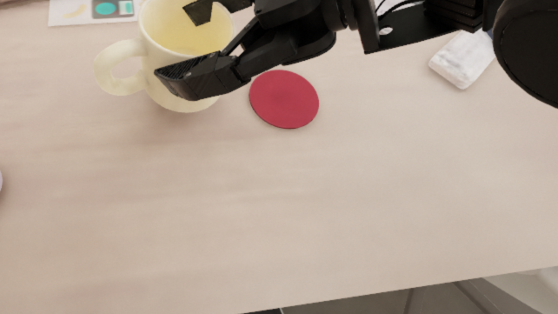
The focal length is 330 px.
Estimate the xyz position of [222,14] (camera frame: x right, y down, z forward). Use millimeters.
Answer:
(-61, -146, 319)

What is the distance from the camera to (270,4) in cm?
23.1

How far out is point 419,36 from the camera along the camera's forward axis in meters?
0.259

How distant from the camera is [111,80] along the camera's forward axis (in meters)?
0.283

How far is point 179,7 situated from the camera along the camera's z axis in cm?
32.1

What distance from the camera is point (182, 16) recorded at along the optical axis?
33.3cm

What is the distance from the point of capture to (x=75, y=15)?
397 mm

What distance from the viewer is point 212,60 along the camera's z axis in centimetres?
24.8

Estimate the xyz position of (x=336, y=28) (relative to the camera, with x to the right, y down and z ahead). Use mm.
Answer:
(40, -98, 251)

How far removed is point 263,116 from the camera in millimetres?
398

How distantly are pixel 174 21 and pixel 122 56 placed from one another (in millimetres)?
92

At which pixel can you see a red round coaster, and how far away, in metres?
(282, 102), 0.415 metres
